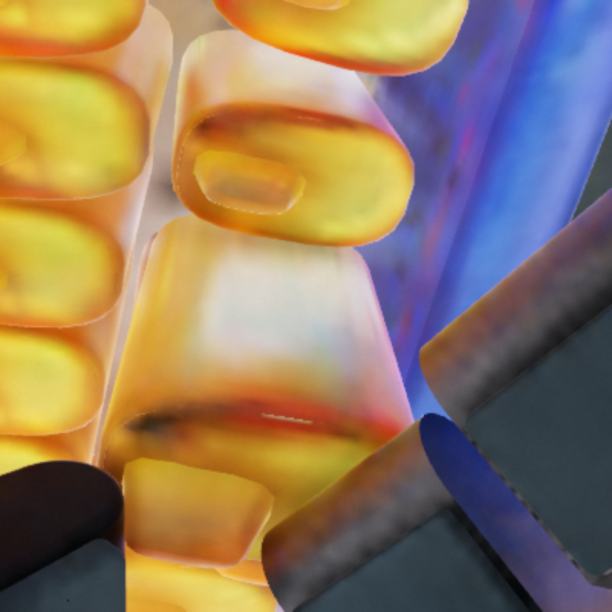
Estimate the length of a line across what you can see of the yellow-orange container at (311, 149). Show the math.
Actual span ≈ 4.3 cm
Edge pixels: (174, 115), (414, 175)
Span in pixels = sqrt((414 - 174)^2 + (175 - 115)^2) = 247 px
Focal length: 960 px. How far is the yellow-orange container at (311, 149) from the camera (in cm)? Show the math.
Depth = focal length * actual span / span in pixels = 960 * 4.3 / 247 = 16.7 cm
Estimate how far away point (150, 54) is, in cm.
18.2
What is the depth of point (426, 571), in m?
0.094
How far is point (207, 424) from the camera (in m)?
0.115
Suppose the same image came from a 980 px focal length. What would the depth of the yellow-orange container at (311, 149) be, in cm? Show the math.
Depth = focal length * actual span / span in pixels = 980 * 4.3 / 247 = 17.1 cm
